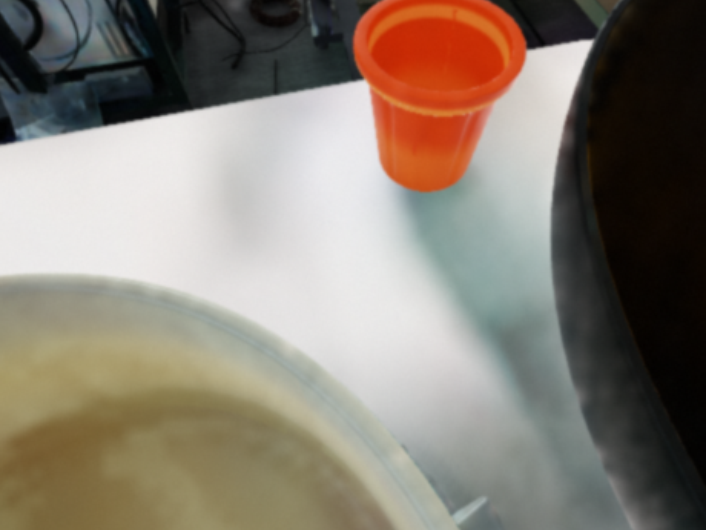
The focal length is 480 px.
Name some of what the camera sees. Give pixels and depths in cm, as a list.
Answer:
- orange container [425, 49]: 15.3 cm

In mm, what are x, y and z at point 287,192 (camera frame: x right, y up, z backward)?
(-23, 31, -173)

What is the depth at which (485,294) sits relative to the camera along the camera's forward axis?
155 millimetres

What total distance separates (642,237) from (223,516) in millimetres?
118

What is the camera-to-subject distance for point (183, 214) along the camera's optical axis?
6.74 inches

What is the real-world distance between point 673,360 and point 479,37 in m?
0.104

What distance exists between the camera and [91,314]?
7.4 cm

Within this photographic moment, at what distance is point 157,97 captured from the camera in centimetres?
154.4

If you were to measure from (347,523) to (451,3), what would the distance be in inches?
5.48

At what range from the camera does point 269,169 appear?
177mm

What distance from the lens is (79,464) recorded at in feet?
0.376

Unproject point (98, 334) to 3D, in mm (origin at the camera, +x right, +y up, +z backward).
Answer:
(-39, -8, -82)

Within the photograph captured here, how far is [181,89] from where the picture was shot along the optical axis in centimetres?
153.3

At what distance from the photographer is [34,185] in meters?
0.179

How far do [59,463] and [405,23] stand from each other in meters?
0.145
